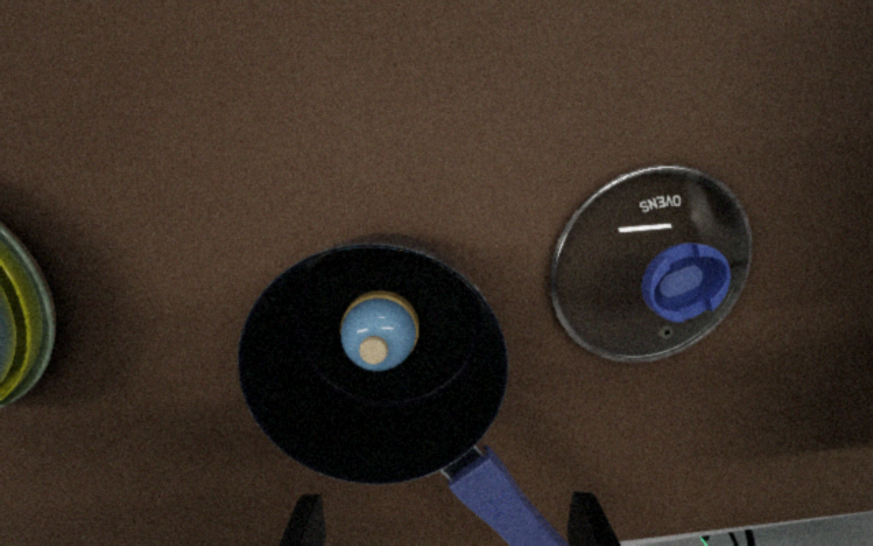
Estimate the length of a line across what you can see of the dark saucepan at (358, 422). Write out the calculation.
Real size ≈ 16.2 cm
Edge pixels: (278, 447), (508, 376)
Size in pixels = √((508 − 278)² + (447 − 376)²) = 241 px
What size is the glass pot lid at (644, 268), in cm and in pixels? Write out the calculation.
Real size ≈ 17.0 cm
Edge pixels: (574, 339), (726, 187)
Size in pixels = √((726 − 574)² + (339 − 187)²) = 215 px
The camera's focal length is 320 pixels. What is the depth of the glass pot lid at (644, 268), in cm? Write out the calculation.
Distance from the camera = focal length × real size ÷ size in pixels = 320 × 17.0 ÷ 215 = 25.3 cm
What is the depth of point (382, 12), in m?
0.225
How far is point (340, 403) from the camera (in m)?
0.281
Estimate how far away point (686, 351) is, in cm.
30.0
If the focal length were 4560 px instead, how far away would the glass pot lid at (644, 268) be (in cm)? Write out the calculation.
Distance from the camera = focal length × real size ÷ size in pixels = 4560 × 17.0 ÷ 215 = 360.6 cm
